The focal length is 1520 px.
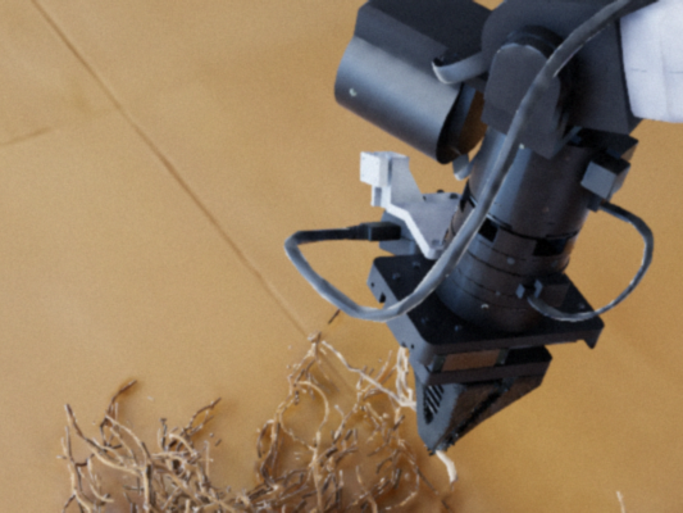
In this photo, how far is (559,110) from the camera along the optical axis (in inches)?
23.98

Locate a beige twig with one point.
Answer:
(404, 398)

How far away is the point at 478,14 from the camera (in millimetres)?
679

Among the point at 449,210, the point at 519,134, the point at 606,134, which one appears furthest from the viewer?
the point at 449,210

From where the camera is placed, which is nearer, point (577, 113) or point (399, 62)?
point (577, 113)

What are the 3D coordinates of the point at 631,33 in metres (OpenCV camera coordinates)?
(0.111, -0.085, 0.582)

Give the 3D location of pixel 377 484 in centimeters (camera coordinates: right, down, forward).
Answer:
(2.5, 16.0, 106.9)

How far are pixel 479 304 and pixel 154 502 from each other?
42.5 cm

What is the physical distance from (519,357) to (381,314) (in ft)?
0.41

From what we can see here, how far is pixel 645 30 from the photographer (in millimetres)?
577

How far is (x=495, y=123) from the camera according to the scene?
0.64 meters

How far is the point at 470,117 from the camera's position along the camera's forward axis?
684 millimetres

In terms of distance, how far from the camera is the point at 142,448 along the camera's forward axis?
0.97m

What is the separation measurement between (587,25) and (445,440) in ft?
0.89

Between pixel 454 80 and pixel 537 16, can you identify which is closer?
pixel 537 16

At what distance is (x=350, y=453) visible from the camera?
1071 millimetres

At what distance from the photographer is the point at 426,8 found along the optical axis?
67.8 centimetres

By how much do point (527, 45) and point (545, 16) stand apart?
0.048 ft
